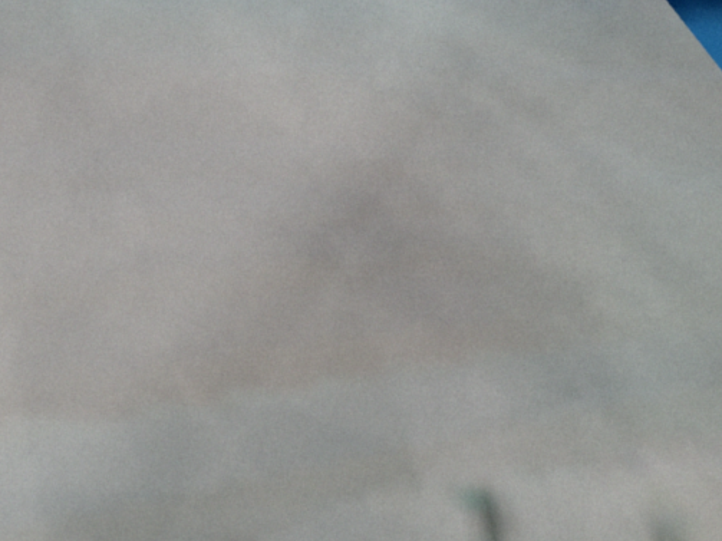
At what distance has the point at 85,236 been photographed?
0.030 m

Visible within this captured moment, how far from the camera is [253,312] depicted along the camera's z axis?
29 millimetres

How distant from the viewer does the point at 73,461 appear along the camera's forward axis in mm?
23

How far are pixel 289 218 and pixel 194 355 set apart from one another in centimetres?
1.1

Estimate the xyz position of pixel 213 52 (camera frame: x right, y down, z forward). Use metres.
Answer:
(-0.012, -0.018, 0.042)

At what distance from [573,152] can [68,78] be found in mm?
40

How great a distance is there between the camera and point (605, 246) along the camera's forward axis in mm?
37

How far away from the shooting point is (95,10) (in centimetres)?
4.2

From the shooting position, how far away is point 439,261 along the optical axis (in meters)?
0.033

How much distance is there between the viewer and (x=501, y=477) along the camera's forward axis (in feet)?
0.086

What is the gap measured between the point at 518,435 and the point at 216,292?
1.9cm

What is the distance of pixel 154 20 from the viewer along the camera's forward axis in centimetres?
4.3

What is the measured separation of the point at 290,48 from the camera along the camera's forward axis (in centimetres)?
4.4

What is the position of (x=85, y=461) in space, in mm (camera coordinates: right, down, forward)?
(-13, 9, 23)

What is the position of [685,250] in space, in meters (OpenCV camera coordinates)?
(0.024, -0.001, 0.038)

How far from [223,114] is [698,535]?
39mm

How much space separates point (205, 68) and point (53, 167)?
1.5cm
